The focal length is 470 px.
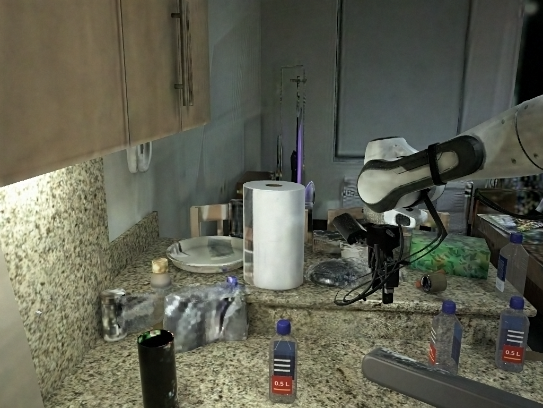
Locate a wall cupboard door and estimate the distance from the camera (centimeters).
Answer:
(155, 86), 80.5 centimeters

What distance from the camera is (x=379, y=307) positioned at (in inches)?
49.67

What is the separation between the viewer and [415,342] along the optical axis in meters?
1.28

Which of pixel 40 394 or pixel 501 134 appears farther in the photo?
pixel 40 394

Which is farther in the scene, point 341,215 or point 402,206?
point 341,215

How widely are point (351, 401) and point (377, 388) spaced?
83 millimetres

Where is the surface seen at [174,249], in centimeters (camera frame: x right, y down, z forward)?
(-32.8, 15.4, 158.3)

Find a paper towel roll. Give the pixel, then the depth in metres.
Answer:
(263, 245), 1.307 metres

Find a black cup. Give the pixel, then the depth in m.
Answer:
[159, 343], 1.024 m

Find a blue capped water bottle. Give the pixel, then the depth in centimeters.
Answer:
[509, 260], 123.6 centimeters

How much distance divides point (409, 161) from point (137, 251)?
106.8 centimetres

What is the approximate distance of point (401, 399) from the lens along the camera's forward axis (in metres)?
1.04

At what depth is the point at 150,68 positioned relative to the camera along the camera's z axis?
780 millimetres

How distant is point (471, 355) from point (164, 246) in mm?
1049

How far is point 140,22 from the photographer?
733mm

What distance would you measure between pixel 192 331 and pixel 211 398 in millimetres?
214

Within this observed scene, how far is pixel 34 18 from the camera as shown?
0.46m

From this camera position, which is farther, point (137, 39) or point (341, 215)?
point (341, 215)

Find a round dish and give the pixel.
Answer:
(217,257)

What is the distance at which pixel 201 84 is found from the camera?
3.666ft

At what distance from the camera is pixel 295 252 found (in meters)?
1.31

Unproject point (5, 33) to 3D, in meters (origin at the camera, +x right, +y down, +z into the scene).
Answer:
(-0.239, -0.153, 0.421)
